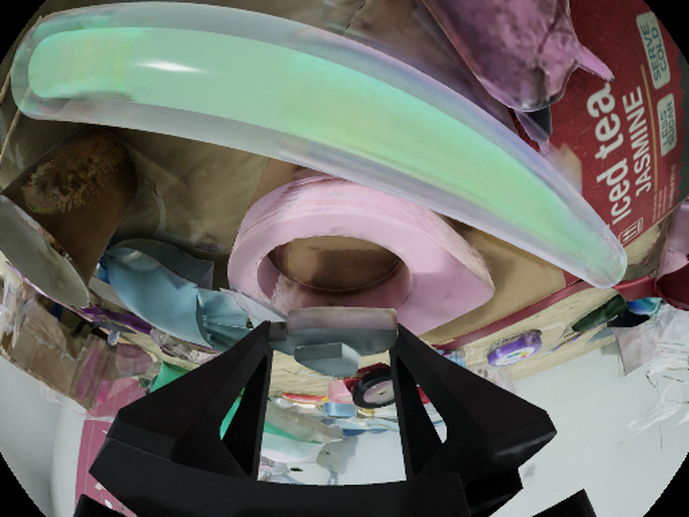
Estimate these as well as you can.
Operator: Of the two, the iridescent curved strip at <318, 125> and the spot at pixel <123, 174>, which one is farther back?
Robot: spot at pixel <123, 174>
Operator: distance from the brown cardboard cylinder at <67, 237> to the spot at pixel <249, 244>? In mm, please.
Robot: 68
Operator: please estimate depth for the brown cardboard cylinder at <67, 237>
In mm, please.
Robot: 56
Operator: Determine the distance from the spot at pixel <272, 220> to the spot at pixel <248, 271>. In mm, please.
Robot: 29
Operator: how far is it the iridescent curved strip at <318, 125> to the pink glue gun at <521, 61>
In mm, please.
Robot: 55
Operator: How far off is the spot at pixel <380, 203> from the spot at pixel <505, 119>? In mm, please.
Robot: 60
Operator: Where along the depth axis is the pink glue gun at <521, 61>, counting from the camera? In mm, please.
Robot: 45
